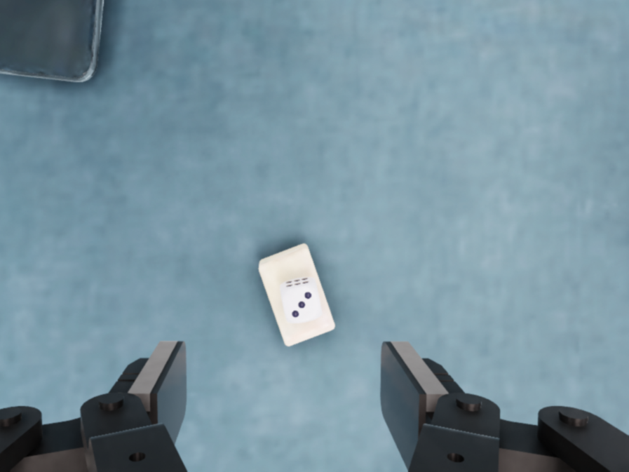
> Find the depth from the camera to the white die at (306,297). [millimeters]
Around 240 mm.
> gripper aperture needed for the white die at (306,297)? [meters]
Around 0.017 m across.
